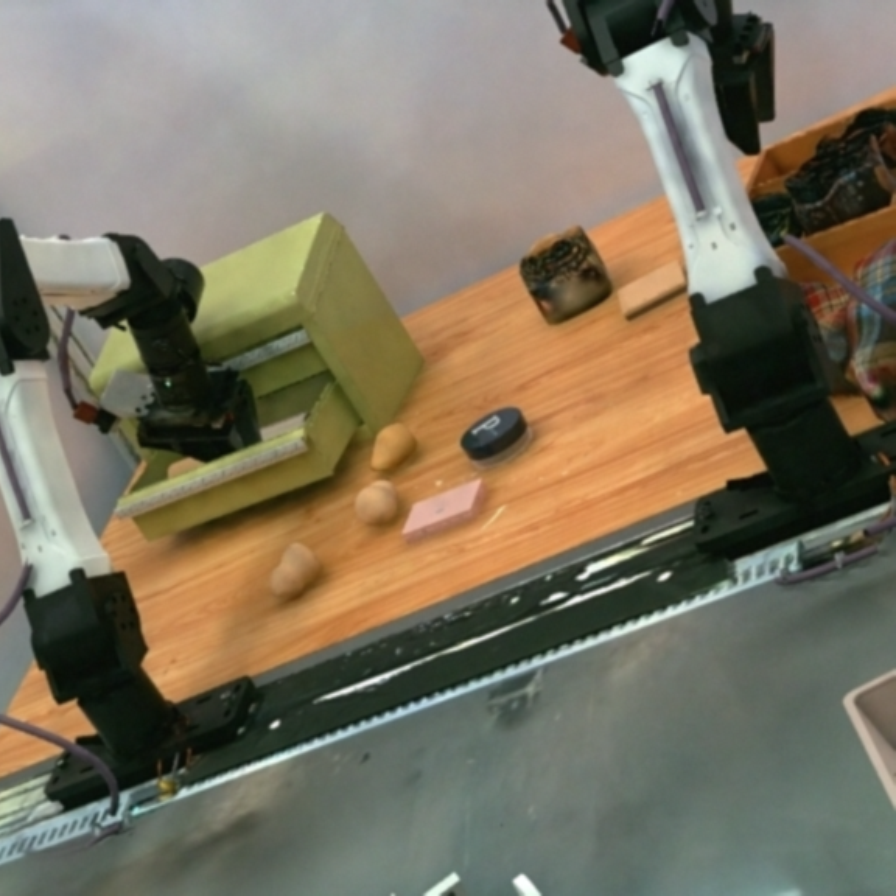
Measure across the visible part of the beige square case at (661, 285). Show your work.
True span ≈ 6.9 cm
Endpoints: (620, 307), (684, 274)
Span in the image = √((684 − 620)² + (307 − 274)²) = 72 px
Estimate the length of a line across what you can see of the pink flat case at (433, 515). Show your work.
True span ≈ 7.8 cm
Endpoints: (404, 527), (485, 496)
Span in the image = √((485 − 404)² + (527 − 496)²) = 87 px
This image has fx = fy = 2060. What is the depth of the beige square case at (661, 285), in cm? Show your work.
Depth = focal length × true span ÷ span in the image = 2060 × 6.9 ÷ 72 = 197.4 cm
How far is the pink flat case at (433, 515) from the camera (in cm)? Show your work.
Depth = focal length × true span ÷ span in the image = 2060 × 7.8 ÷ 87 = 184.7 cm
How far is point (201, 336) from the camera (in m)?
2.102
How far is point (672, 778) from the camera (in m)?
1.310
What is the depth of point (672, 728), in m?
1.358
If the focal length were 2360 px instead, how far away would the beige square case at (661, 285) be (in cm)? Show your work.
Depth = focal length × true span ÷ span in the image = 2360 × 6.9 ÷ 72 = 226.2 cm
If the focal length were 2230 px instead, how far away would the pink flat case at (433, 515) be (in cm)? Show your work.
Depth = focal length × true span ÷ span in the image = 2230 × 7.8 ÷ 87 = 199.9 cm
